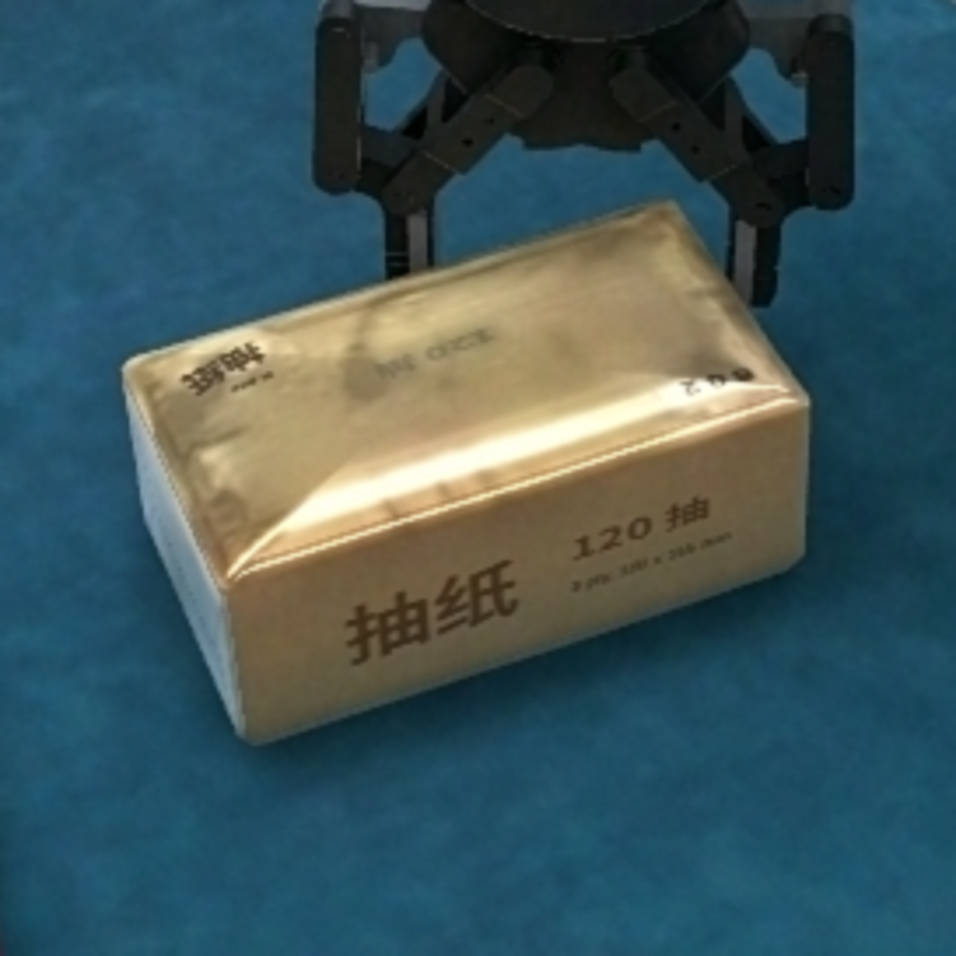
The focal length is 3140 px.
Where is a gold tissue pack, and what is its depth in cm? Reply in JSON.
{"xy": [628, 463], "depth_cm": 79.5}
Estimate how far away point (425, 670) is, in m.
0.816
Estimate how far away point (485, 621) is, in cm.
81.2
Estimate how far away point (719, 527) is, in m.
0.823
